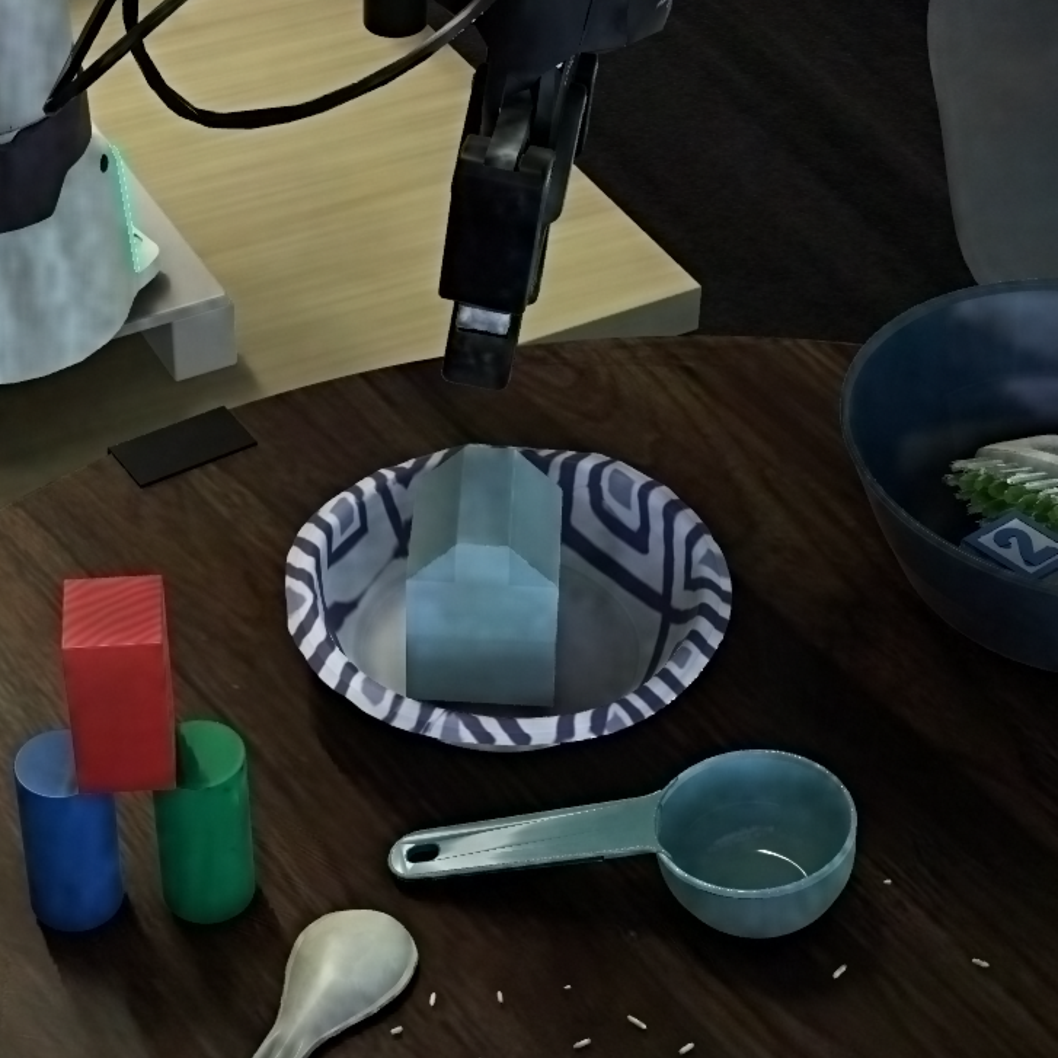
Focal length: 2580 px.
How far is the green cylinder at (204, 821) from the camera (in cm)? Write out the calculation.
Real span ≈ 2.9 cm
Edge pixels: (156, 825), (250, 818)
Span in pixels = √((250 − 156)² + (825 − 818)²) = 94 px
Distance = focal length × real span ÷ span in pixels = 2580 × 2.9 ÷ 94 = 79.6 cm
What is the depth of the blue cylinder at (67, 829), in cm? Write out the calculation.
Real span ≈ 2.9 cm
Edge pixels: (22, 836), (117, 823)
Span in pixels = √((117 − 22)² + (836 − 823)²) = 96 px
Distance = focal length × real span ÷ span in pixels = 2580 × 2.9 ÷ 96 = 77.9 cm
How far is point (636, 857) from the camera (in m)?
0.820
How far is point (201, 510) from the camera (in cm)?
96.0
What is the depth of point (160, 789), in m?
0.765
